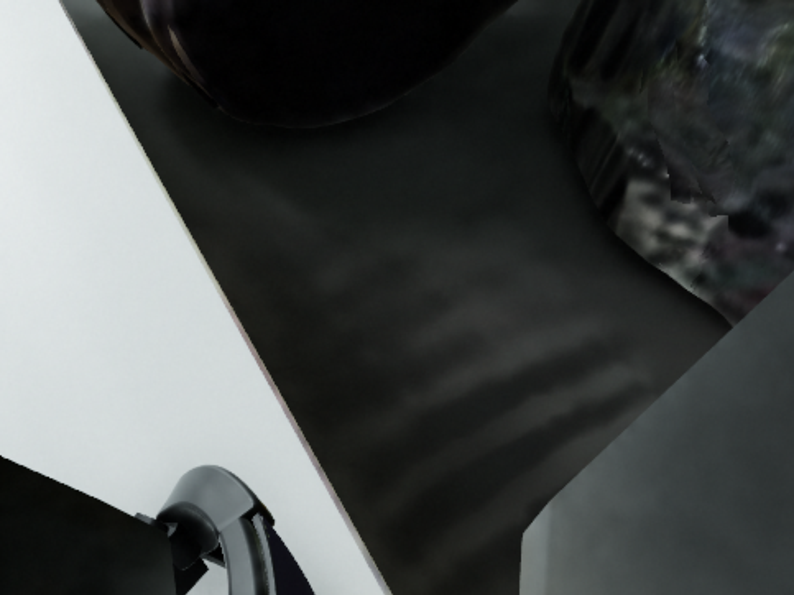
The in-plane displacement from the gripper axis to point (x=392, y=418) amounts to 0.008 meters left and 0.131 meters down.
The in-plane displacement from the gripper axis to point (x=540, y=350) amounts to 0.078 meters right and 0.110 meters down.
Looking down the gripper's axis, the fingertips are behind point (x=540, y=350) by 0.358 meters.
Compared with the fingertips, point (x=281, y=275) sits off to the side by 0.084 meters left.
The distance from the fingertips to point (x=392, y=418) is 0.338 meters.
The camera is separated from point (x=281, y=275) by 0.507 meters.
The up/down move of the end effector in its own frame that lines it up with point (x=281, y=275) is 0.082 meters down.
